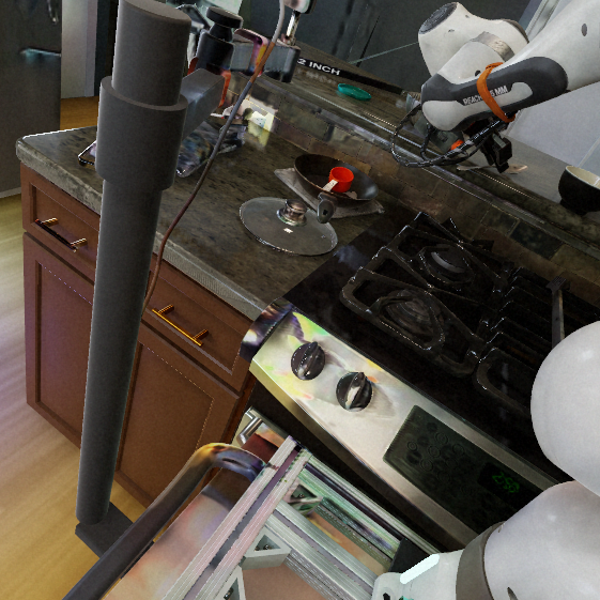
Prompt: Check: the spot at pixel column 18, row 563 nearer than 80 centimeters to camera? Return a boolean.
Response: false

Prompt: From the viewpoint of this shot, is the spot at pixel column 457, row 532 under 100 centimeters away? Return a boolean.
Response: true

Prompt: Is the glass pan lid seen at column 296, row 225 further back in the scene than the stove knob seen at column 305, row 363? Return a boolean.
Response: true

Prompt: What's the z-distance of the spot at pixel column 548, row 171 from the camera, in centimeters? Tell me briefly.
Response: I'd estimate 115 centimeters.

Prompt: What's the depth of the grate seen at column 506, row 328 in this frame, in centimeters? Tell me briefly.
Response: About 77 centimeters from the camera.

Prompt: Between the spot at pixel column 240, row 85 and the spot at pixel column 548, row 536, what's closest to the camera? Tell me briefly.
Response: The spot at pixel column 548, row 536, it seems.

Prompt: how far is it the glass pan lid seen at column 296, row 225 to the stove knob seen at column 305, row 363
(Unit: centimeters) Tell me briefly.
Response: About 31 centimeters.

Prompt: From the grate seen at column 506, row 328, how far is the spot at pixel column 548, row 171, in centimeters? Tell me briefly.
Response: ~59 centimeters

